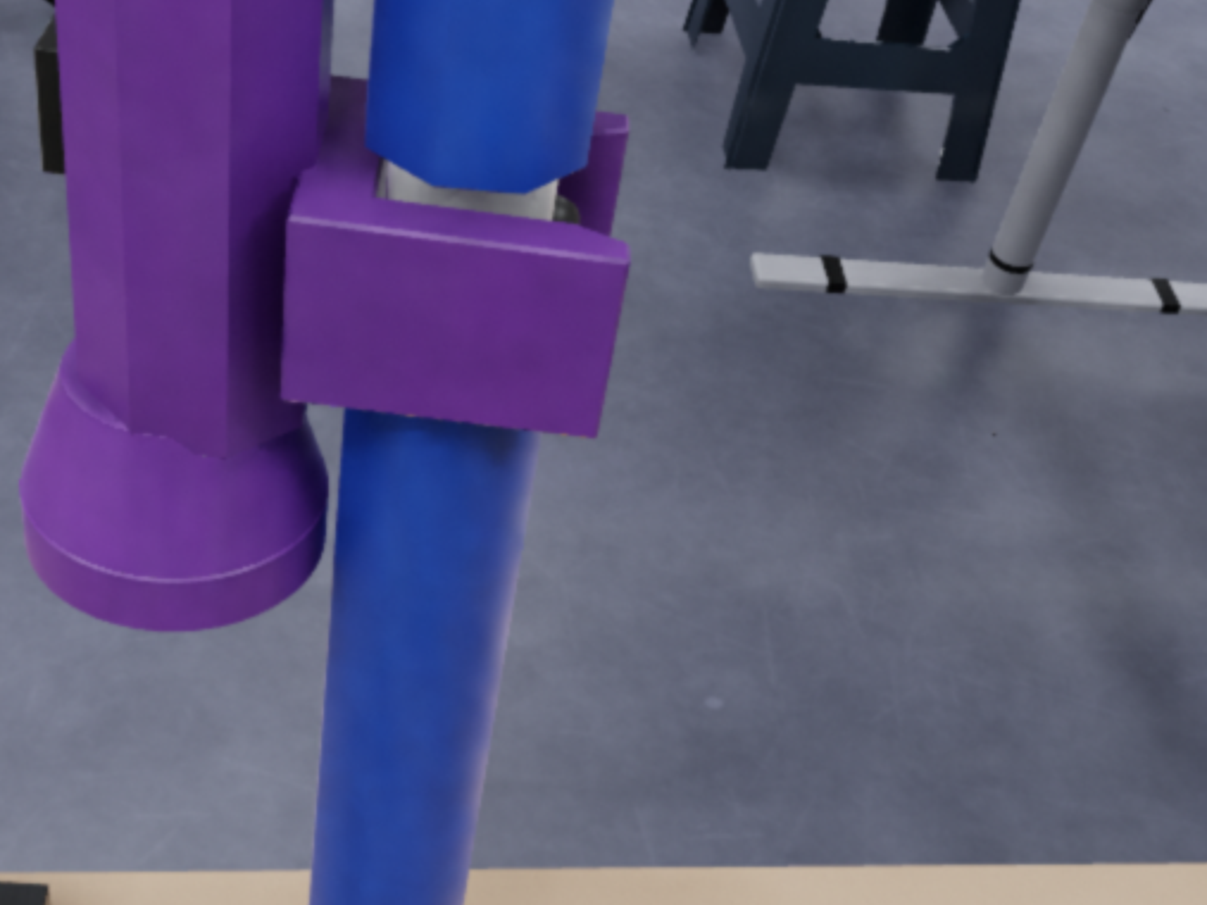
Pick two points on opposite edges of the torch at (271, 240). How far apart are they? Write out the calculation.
Actual span ~ 4.1 cm
Endpoints: (69, 234), (630, 253)
Span in pixels = sqrt((630 - 69)**2 + (253 - 234)**2) = 561 px
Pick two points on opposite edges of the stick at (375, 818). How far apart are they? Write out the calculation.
Actual span ~ 1.6 cm
Endpoints: (314, 814), (475, 825)
Span in pixels = sqrt((475 - 314)**2 + (825 - 814)**2) = 161 px
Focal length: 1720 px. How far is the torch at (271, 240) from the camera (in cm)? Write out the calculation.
Distance = focal length * actual span / span in pixels = 1720 * 4.1 / 561 = 12.6 cm
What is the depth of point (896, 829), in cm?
157.5
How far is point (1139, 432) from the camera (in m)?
2.016
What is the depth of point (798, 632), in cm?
172.5
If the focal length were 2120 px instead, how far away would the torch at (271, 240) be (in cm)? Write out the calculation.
Distance = focal length * actual span / span in pixels = 2120 * 4.1 / 561 = 15.5 cm
